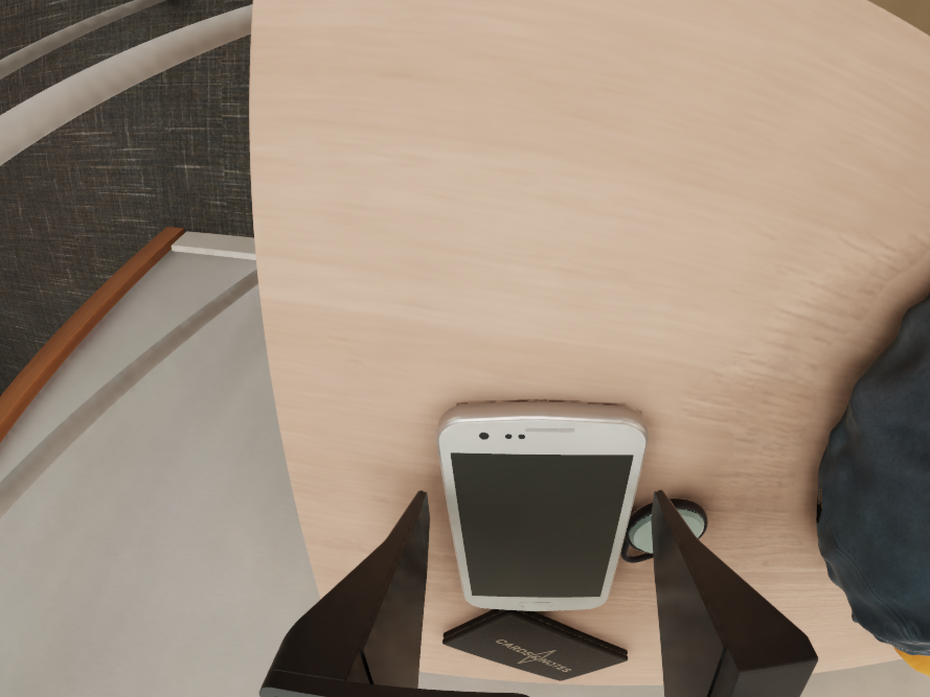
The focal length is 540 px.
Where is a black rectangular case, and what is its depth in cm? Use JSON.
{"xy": [525, 649], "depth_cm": 27.6}
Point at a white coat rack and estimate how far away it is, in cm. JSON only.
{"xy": [18, 123], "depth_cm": 12.1}
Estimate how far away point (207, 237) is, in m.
0.815
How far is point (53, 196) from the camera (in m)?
0.747
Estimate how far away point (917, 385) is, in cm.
12.3
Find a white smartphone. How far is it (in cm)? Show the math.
Position in the image: (537, 523)
Endpoints: (446, 506), (632, 506)
Size in pixels = 632 − 446 = 186 px
Physical size ≈ 6.6 cm
Depth = focal length × physical size ÷ size in pixels = 540 × 6.6 ÷ 186 = 19.2 cm
